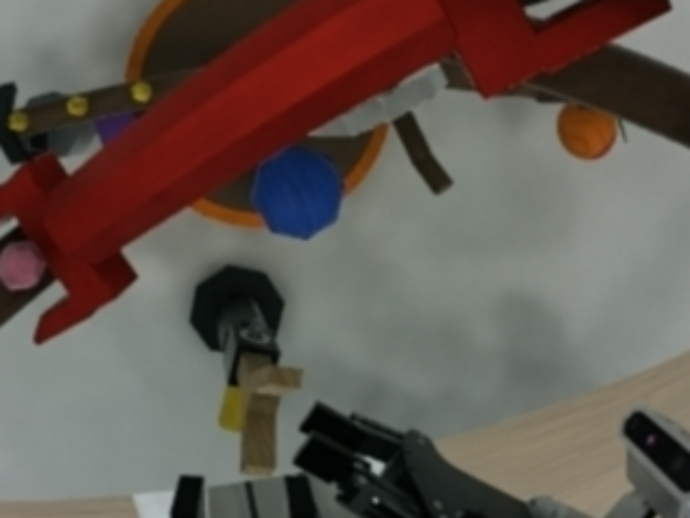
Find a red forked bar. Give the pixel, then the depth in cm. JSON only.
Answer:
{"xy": [322, 42], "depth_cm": 4.4}

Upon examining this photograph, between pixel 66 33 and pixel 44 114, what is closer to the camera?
pixel 44 114

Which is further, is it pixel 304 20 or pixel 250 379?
pixel 250 379

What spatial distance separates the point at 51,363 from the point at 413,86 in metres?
0.266

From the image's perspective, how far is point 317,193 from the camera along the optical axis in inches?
7.03

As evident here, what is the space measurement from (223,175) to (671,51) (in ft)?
1.482

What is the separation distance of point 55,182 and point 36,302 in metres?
0.235

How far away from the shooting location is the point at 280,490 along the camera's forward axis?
634 millimetres

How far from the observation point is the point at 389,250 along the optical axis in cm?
30.7

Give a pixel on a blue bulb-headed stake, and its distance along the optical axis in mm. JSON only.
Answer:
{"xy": [291, 208], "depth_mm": 178}

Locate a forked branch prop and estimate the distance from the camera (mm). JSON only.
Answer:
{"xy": [265, 403], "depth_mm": 185}

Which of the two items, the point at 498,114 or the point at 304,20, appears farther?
the point at 498,114

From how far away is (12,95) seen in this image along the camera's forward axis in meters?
0.127

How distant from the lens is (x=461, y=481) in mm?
251

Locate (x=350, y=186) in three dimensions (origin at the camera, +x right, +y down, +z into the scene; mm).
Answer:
(3, -36, 252)

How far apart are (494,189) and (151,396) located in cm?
25.2

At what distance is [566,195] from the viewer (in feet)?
1.117

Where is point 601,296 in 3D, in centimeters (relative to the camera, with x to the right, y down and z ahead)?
(20.8, 3.0, 37.4)

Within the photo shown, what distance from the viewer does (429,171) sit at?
108mm

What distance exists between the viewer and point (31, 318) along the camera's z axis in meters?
0.251
